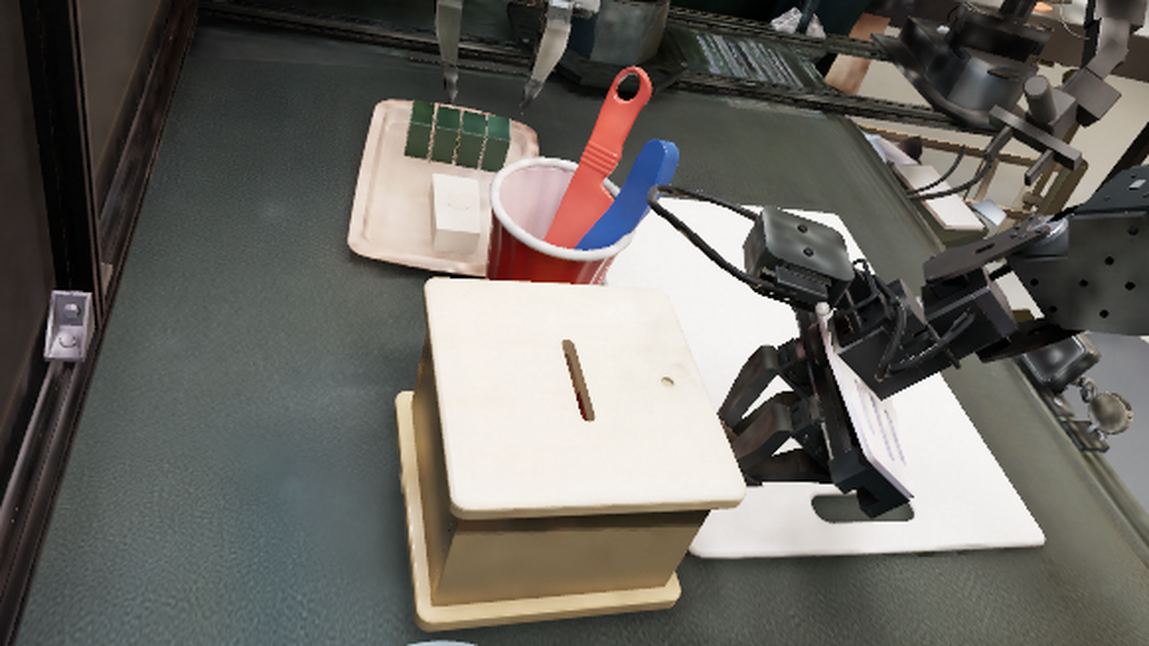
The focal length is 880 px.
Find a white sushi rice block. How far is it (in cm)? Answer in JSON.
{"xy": [464, 206], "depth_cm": 69.5}
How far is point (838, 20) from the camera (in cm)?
125.7
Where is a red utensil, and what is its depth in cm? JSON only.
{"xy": [611, 123], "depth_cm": 60.6}
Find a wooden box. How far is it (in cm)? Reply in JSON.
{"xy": [516, 498], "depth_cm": 39.9}
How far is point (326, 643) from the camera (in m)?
0.439
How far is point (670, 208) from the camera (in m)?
0.810
